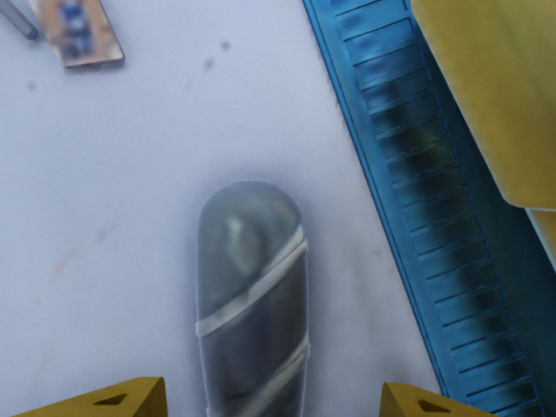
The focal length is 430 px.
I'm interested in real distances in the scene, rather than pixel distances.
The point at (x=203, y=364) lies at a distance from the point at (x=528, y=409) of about 8.5 cm.
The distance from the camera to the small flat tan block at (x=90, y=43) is 10.5 cm.
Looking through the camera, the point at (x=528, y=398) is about 11.2 cm away.
